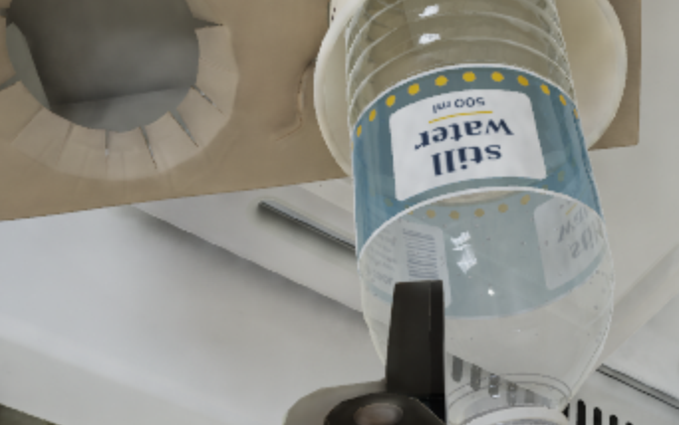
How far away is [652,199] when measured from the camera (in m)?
0.48

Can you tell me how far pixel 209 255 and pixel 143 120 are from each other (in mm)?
93

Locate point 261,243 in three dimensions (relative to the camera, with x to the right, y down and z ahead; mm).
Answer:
(-33, 13, 492)

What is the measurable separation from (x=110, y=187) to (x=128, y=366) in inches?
4.18

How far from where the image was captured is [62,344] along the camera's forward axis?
448 mm

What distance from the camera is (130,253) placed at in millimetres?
482

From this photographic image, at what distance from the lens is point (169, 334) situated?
18.61 inches

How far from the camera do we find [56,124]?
1.206 ft

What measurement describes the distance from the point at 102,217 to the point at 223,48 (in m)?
0.16

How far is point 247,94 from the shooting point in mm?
352

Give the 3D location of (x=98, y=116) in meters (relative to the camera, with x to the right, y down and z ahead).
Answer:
(-0.090, -0.036, 0.436)

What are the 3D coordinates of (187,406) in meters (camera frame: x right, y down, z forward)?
(-0.060, 0.077, 0.465)

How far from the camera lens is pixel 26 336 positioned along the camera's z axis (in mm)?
444

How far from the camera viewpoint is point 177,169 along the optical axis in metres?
0.37

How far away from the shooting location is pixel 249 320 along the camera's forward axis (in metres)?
0.49
